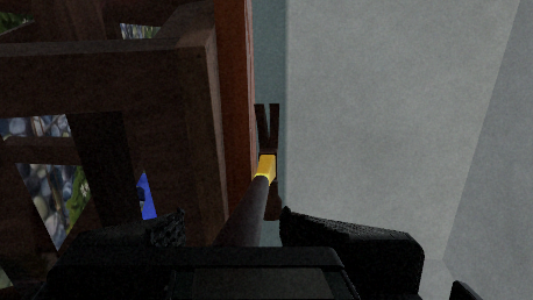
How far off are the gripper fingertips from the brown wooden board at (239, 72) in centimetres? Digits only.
11.8
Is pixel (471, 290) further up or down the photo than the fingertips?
Down.
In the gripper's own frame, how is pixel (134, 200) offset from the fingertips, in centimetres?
left by 10.6 / down by 8.8 / forward by 22.5
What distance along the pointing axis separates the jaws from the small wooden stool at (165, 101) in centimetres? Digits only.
6.6
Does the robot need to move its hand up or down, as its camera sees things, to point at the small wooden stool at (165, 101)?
up
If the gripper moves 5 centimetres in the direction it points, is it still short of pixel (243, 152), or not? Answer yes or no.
Yes.
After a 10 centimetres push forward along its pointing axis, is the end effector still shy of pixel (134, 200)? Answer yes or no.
Yes.
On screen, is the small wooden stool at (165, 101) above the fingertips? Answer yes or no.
Yes.
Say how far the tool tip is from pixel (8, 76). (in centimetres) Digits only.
14.8
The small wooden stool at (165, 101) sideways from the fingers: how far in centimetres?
left by 4.0
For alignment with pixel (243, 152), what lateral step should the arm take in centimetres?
right by 1.2
